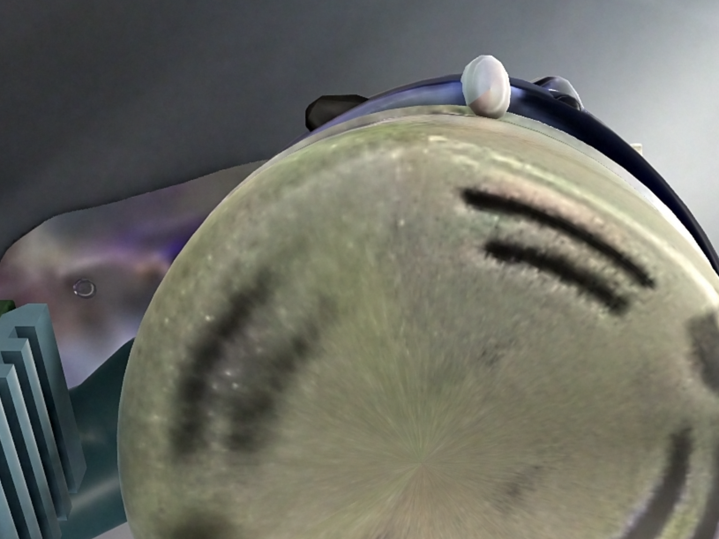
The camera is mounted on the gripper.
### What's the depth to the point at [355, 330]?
80 mm

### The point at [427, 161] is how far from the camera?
79 mm

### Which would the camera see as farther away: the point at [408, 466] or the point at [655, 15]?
the point at [655, 15]

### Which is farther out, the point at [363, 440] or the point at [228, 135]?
the point at [228, 135]

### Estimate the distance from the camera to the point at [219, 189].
261 mm

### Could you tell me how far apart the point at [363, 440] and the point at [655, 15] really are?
314 mm

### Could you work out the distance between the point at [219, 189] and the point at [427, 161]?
189 mm

